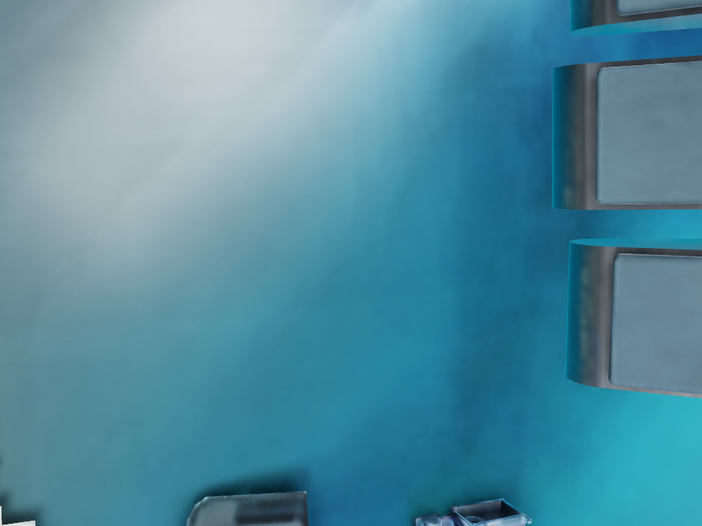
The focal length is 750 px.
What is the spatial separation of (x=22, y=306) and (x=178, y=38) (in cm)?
5.2

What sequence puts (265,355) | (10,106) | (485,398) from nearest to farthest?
(10,106)
(265,355)
(485,398)

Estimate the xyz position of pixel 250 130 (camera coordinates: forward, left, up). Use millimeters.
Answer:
(137, 18, 24)

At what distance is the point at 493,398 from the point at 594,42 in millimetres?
81

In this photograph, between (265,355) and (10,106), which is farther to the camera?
(265,355)

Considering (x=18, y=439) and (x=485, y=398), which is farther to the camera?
(x=485, y=398)

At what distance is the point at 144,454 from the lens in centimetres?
13.6

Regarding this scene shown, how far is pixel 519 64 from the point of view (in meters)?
0.16

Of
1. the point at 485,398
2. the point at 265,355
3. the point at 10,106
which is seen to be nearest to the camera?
the point at 10,106

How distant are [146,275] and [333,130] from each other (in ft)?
0.14

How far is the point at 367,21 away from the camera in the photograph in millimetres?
143

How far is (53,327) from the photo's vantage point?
5.03 inches

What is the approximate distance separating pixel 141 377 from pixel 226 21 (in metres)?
0.07

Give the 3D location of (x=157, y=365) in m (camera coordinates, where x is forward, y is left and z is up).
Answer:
(0.135, 0.035, -0.018)

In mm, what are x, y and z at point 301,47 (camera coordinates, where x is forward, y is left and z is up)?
(138, 9, 40)

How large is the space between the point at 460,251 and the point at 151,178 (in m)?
0.06

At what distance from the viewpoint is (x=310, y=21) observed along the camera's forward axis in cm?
13.8

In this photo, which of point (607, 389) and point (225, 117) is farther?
point (607, 389)

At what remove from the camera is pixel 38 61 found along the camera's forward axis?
4.81 inches

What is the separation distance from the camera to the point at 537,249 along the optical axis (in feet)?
0.54

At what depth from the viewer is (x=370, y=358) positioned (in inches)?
5.97

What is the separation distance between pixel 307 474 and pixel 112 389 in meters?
0.04

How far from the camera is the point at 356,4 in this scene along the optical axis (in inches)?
5.57
